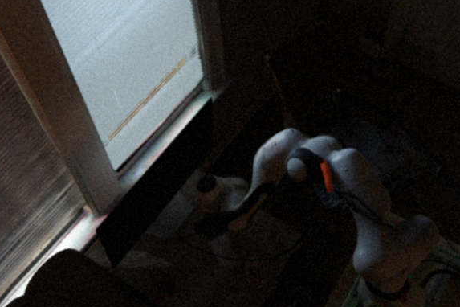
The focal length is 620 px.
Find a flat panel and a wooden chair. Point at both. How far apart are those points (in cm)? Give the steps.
Flat panel: at (165, 202), depth ~ 230.2 cm
Wooden chair: at (283, 55), depth ~ 242.4 cm
Difference in the image plane ~ 72.0 cm
Depth difference = 242.4 - 230.2 = 12.2 cm
Distance = sqrt(difference in the image plane**2 + depth difference**2) = sqrt(72.0**2 + 12.2**2) = 73.0 cm
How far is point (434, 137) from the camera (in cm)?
314.3
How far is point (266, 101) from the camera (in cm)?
335.7
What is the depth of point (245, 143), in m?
3.22
